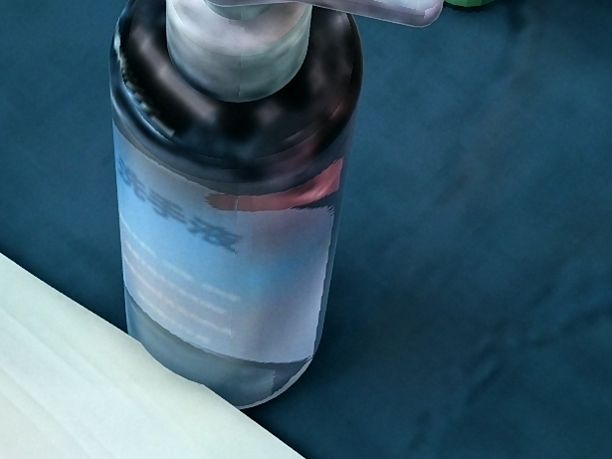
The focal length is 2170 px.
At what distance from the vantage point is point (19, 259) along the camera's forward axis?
0.51m

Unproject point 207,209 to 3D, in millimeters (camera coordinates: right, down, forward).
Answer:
(-18, -4, 395)

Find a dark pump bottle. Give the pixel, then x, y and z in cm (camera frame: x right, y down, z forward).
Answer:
(216, 170), at (-1.6, -1.0, 38.1)

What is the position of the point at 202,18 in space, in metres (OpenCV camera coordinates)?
(-0.017, -0.035, 0.362)

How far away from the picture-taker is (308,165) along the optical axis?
386 millimetres

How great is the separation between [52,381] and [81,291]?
0.154 ft

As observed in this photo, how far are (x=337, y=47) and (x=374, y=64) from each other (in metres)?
0.15

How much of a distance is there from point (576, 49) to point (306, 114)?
6.66 inches

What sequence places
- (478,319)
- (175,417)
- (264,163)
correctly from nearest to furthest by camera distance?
(264,163), (175,417), (478,319)

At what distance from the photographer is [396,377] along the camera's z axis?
1.657ft

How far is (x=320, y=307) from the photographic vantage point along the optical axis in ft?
1.55

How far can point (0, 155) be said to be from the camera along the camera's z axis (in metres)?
0.52

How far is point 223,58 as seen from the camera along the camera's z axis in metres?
0.36

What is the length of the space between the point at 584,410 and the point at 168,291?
11.6cm

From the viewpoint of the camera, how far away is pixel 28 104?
1.727 ft

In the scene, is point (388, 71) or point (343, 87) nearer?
point (343, 87)

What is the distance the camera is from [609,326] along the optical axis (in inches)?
20.09
